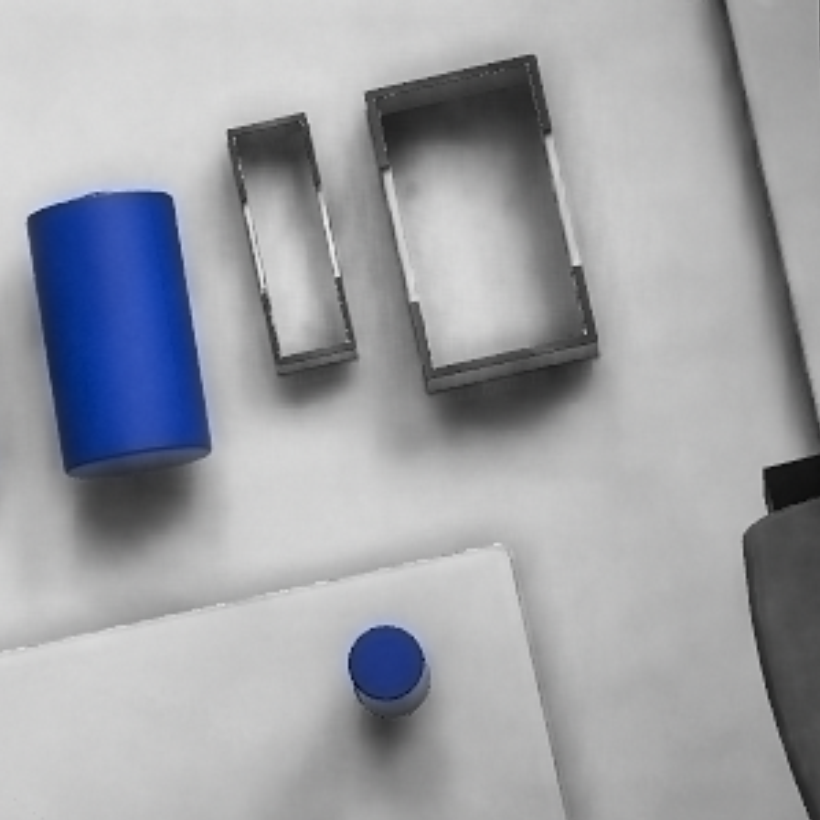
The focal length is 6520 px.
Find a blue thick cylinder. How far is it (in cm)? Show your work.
Pixel: (135, 272)
Endpoints: (97, 192), (140, 474)
Apparent span = √((140 − 97)² + (474 − 192)²) = 285 px
Actual span ≈ 6.3 cm
Depth = focal length × actual span ÷ apparent span = 6520 × 6.3 ÷ 285 = 144.1 cm
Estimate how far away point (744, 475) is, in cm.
144.3
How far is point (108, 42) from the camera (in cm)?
146.7
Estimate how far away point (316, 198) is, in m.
1.459
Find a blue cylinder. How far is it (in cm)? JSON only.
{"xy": [399, 656], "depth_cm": 139.9}
